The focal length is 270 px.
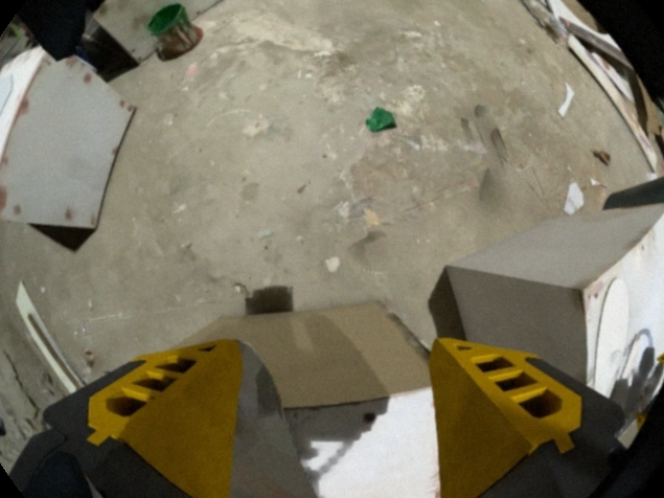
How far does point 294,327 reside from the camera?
14.41 inches

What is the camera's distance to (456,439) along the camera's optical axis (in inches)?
2.24

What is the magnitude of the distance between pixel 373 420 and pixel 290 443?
0.064 m

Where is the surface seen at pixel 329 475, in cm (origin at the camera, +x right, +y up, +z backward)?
(-0.2, -18.4, -16.7)

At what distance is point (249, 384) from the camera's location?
6.43 inches

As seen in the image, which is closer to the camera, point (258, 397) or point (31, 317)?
point (258, 397)

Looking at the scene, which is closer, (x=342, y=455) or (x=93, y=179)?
(x=342, y=455)

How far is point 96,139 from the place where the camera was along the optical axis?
38.4 centimetres

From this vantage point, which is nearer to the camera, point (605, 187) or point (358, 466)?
point (358, 466)

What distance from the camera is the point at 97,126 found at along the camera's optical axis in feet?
1.217

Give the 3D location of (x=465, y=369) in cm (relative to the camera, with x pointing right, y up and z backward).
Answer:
(3.5, -3.1, -6.0)

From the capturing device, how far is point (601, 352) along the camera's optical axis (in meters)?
0.154

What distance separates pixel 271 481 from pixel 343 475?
6.2 cm

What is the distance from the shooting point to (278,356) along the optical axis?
26.3 cm

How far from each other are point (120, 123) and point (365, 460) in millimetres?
731

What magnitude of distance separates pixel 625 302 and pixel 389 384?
0.260 metres

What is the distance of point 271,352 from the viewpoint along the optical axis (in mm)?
277

